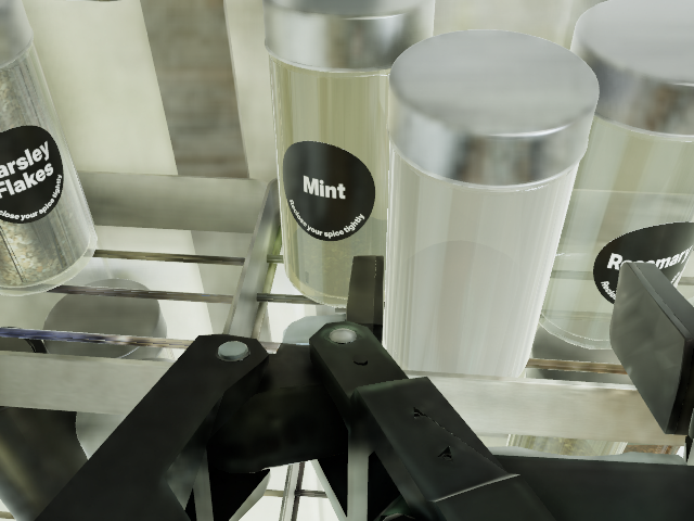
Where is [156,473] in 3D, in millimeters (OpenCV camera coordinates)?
(-24, 27, 89)

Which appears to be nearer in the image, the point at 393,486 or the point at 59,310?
the point at 393,486

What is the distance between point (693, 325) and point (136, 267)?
0.22 meters

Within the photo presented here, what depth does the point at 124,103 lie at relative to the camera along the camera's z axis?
237 mm

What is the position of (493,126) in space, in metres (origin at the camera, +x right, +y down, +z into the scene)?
(0.028, -0.026, 0.136)

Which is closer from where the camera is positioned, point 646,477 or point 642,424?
point 646,477

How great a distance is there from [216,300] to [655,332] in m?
0.14

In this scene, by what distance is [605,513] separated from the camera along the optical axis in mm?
87

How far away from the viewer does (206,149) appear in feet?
0.80

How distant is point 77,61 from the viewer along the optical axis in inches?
8.97

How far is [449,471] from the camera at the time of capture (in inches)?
3.31

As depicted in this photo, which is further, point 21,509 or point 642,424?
point 21,509

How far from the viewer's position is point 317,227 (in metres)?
0.20

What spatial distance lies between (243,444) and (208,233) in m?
0.16

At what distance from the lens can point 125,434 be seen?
0.10 metres

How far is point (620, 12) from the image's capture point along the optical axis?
0.560 ft

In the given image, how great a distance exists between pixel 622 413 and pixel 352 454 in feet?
0.37
